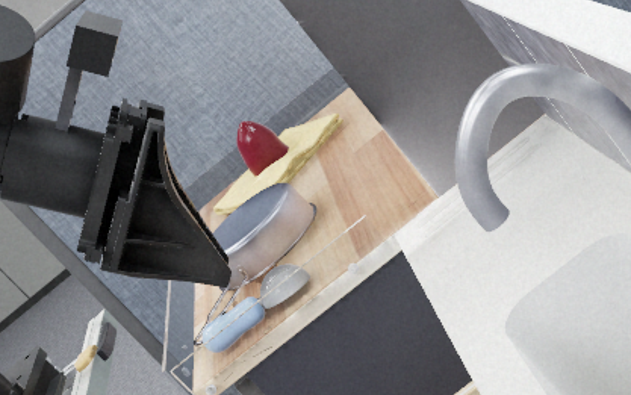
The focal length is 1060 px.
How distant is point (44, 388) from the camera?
89.8 cm

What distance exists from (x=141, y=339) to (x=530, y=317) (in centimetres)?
70.5

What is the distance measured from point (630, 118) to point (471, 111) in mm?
60

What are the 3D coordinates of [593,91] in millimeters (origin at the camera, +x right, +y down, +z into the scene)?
(101, -38, 384)

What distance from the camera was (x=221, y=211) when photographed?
0.99m

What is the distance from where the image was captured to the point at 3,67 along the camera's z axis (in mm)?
607

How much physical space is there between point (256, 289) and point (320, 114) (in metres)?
0.32

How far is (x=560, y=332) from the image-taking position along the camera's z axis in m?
0.51

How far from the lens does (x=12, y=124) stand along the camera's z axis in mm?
666

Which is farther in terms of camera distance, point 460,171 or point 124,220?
point 124,220

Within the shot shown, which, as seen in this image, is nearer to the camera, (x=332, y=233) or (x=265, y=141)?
(x=332, y=233)

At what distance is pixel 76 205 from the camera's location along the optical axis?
673 millimetres

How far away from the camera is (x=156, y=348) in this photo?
1.15 metres

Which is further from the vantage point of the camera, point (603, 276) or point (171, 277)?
point (171, 277)

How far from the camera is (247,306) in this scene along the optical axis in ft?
2.30

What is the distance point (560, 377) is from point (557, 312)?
1.24 inches

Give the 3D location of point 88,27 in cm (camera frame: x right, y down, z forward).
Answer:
(-13.4, -10.0, 62.8)
